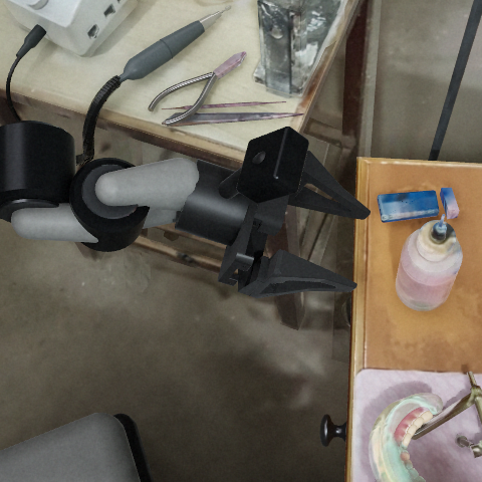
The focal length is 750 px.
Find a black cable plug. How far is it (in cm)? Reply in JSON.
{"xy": [30, 44], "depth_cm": 89.7}
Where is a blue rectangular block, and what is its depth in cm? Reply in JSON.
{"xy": [424, 203], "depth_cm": 65.4}
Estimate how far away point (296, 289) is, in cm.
58.6
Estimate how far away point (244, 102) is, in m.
0.87
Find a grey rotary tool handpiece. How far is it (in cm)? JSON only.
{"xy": [140, 70], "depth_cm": 88.0}
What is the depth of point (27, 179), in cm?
51.2
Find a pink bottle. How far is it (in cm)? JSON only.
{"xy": [427, 284], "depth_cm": 56.6}
